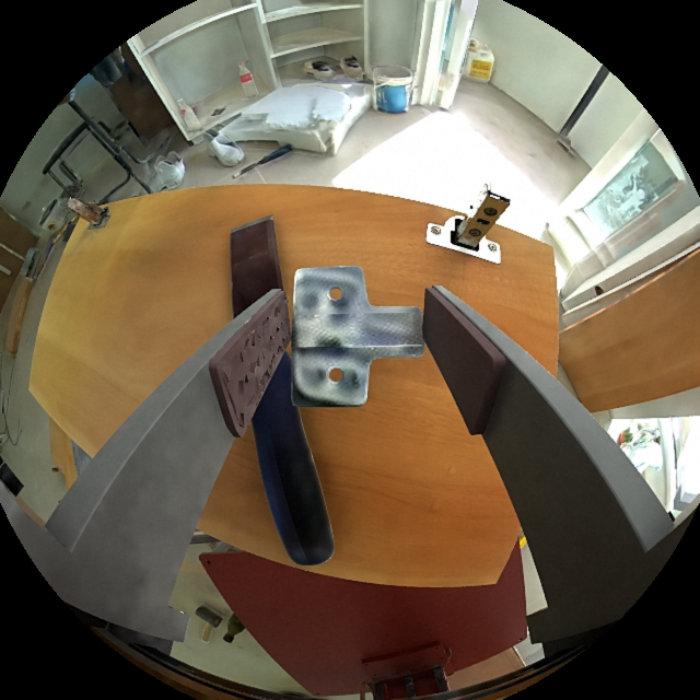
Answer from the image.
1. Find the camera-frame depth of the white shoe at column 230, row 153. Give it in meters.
Approx. 0.741 m
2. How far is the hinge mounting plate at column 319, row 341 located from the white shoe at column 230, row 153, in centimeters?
Approx. 109.0 cm
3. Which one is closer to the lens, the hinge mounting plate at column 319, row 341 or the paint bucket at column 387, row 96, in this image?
The hinge mounting plate
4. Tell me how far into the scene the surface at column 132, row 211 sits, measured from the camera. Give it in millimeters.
Approx. 206 mm
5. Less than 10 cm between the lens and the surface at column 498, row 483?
No
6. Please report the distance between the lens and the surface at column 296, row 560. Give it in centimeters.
Approx. 11.0 cm
